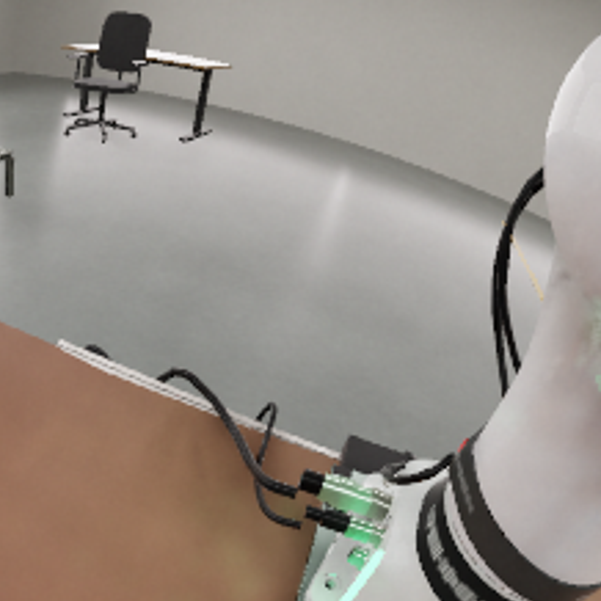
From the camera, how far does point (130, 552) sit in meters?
0.340

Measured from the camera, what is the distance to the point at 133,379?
52.6 cm

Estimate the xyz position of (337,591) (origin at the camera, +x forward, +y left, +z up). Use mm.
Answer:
(323, -32, -207)

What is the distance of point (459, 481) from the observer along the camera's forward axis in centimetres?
24.2

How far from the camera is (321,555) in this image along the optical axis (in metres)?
0.356

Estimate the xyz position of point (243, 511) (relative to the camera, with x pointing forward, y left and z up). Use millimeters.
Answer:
(407, 46, -180)

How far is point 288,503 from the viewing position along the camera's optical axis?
0.429 m

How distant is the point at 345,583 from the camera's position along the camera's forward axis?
329mm

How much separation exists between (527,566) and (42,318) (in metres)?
1.874

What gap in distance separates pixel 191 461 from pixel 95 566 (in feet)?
0.459

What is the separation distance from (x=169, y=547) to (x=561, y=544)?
0.954ft

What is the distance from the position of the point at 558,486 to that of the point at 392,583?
0.130 meters

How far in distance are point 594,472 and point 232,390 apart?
1586mm

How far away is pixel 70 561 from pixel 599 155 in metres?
0.393

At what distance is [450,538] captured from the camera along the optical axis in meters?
0.235

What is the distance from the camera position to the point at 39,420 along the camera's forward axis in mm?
422

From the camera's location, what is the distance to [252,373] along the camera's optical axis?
5.919 ft

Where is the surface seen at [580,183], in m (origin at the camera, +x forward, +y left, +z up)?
(0.113, -0.070, 0.030)
